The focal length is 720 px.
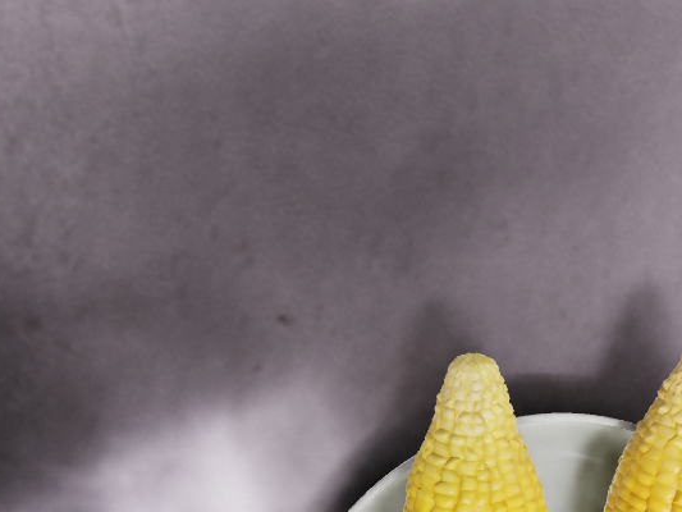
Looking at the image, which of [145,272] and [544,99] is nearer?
[145,272]

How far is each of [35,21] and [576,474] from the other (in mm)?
256

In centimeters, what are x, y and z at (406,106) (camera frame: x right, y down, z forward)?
(2.4, -5.6, 26.8)

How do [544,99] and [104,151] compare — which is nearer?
[104,151]

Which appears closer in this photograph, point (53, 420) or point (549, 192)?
point (53, 420)

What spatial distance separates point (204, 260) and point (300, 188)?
0.142 ft

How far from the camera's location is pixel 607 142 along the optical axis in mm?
279

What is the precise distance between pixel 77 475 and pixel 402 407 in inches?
4.60

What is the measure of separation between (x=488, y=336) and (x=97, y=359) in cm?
14.2

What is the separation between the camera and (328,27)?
0.869 ft

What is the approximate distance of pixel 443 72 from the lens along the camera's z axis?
0.270m

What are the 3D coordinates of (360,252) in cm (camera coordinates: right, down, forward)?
(0.7, -0.1, 26.5)

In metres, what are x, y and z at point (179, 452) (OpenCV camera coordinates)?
(-0.057, 0.070, 0.255)

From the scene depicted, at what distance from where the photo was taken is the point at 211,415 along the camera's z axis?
10.11 inches

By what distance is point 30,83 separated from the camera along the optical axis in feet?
0.822

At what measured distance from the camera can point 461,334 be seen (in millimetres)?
269

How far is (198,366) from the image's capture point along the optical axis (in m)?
0.257

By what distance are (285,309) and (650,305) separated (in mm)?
143

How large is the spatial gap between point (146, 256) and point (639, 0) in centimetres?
21.4

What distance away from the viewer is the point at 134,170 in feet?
0.836

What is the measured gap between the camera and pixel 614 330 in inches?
10.93
